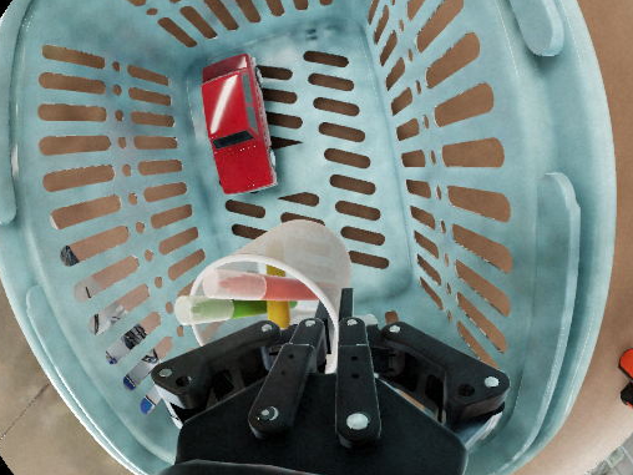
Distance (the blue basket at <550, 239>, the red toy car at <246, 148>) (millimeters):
193
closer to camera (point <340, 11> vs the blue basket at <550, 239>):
blue basket at <550, 239>
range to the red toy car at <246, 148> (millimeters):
197
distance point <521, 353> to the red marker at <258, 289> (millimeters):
125
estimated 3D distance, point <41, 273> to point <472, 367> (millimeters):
186
